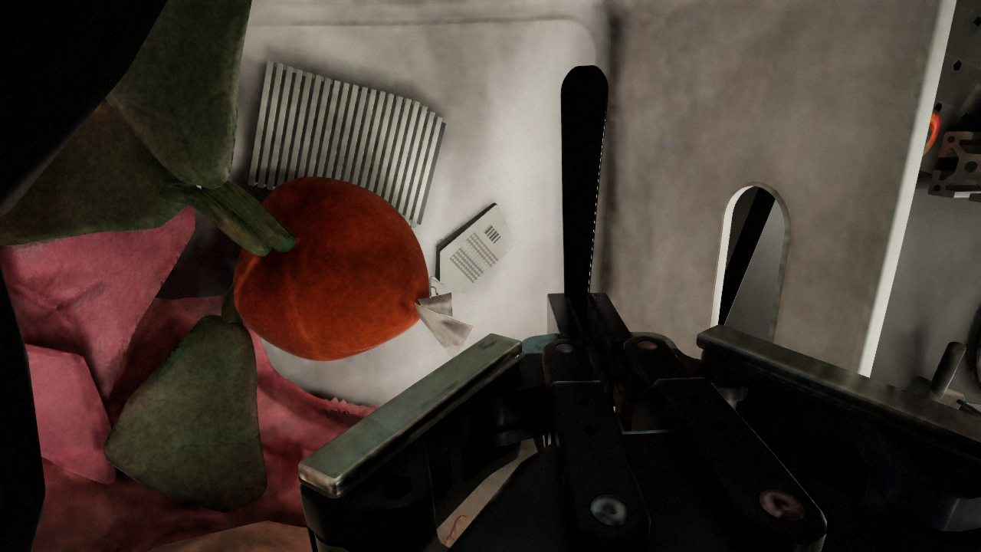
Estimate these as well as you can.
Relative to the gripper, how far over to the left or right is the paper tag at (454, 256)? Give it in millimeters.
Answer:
49 mm to the left, approximately.
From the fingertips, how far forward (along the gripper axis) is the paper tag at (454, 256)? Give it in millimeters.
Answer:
Roughly 98 mm.
